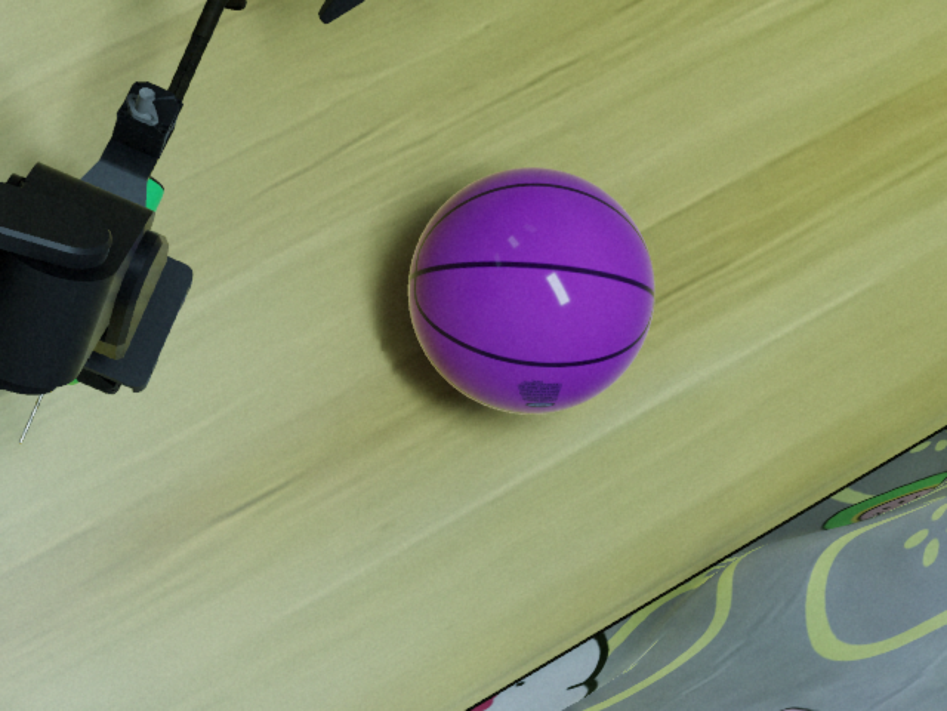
Query: Q: distance between the purple mini basketball near (564, 326) and the green hand pump near (185, 76) (feet)? Answer in JSON.
Result: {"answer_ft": 0.8}
Query: In the real world, how wide is the purple mini basketball (feet)? Answer in JSON.
Result: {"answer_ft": 0.4}
Query: Estimate how far from the lens the green hand pump near (185, 76) is. In feet, please. Answer in JSON.
Result: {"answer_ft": 6.1}
Query: the depth at the purple mini basketball (feet)? Answer in JSON.
Result: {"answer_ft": 6.2}
